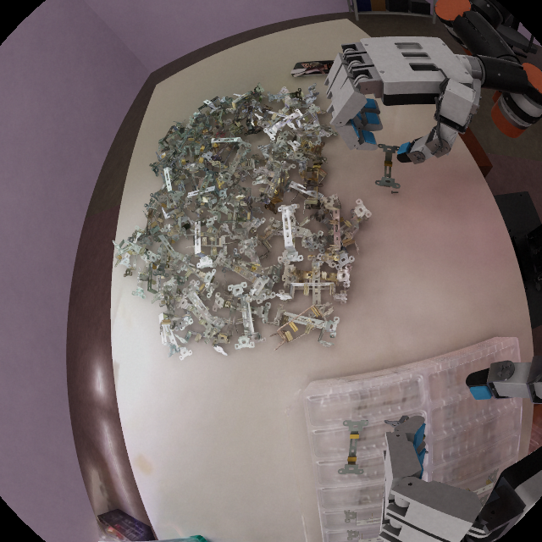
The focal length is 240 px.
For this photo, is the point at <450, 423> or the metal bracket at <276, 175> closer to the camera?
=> The point at <450, 423>.
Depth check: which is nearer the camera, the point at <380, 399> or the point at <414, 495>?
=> The point at <414, 495>.
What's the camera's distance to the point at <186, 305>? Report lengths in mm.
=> 431 mm.
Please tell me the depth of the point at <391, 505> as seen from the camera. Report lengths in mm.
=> 93 mm.
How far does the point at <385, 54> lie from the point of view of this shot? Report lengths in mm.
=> 174 mm.
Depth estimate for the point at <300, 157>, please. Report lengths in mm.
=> 426 mm.
